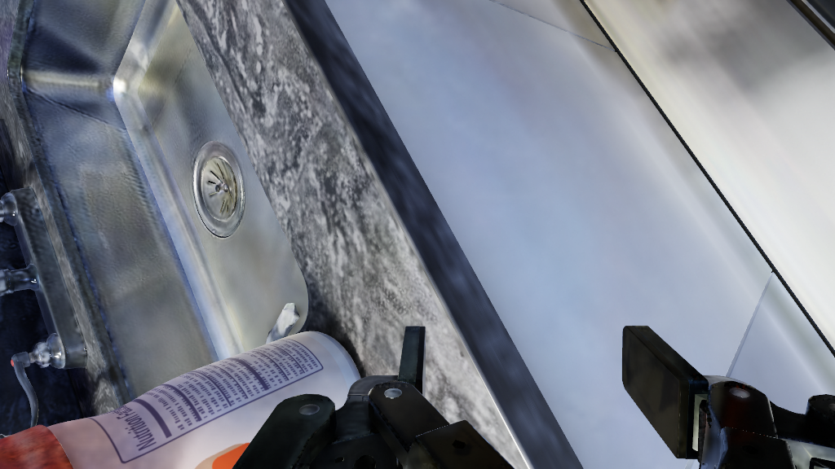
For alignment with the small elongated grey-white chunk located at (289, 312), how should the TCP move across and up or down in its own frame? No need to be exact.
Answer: Left 7in; down 5in.
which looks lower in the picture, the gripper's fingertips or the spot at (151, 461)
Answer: The spot at (151, 461).
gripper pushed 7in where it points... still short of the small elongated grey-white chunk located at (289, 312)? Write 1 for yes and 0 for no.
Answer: 1
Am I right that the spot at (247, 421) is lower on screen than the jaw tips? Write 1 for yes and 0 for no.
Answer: 1.
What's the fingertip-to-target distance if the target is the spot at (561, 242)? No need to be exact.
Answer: Around 9in.
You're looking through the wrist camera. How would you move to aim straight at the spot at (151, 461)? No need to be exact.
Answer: Left 6in; down 2in.
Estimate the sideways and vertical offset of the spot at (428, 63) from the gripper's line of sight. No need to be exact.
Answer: Left 1in; up 5in.
